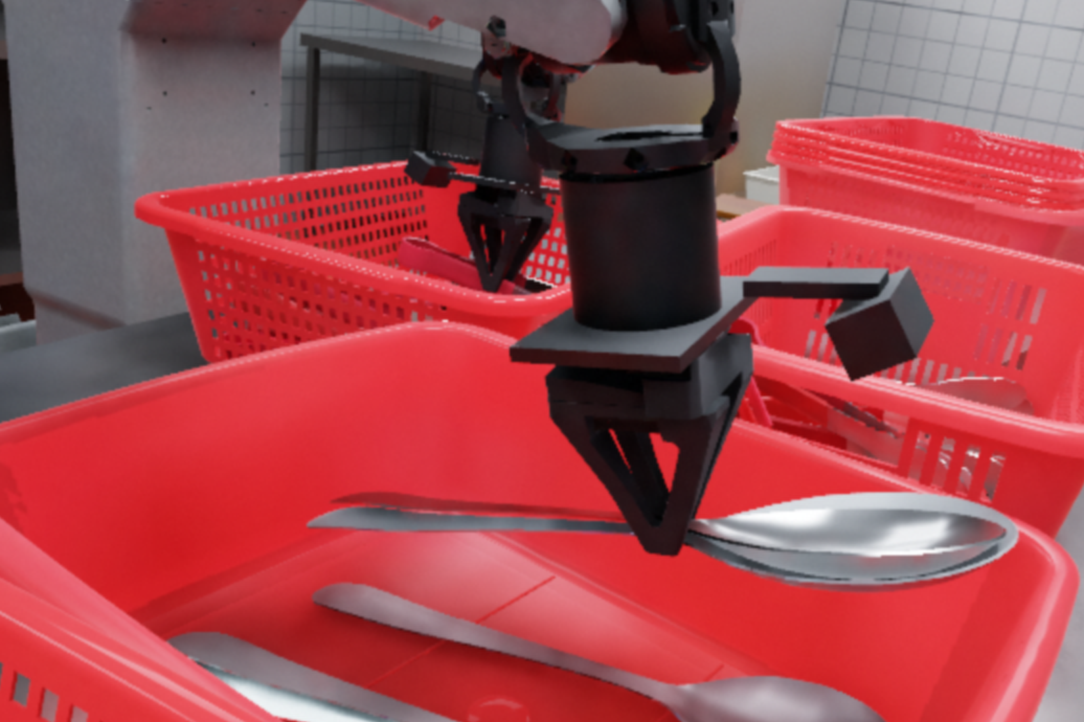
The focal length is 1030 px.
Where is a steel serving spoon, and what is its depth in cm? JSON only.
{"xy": [830, 556], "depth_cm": 35.9}
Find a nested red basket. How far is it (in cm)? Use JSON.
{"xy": [927, 142], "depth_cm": 142.5}
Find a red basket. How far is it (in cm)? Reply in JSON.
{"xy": [441, 223], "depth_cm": 108.1}
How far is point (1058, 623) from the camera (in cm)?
38.4
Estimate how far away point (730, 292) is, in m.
0.408
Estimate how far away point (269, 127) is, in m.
1.026
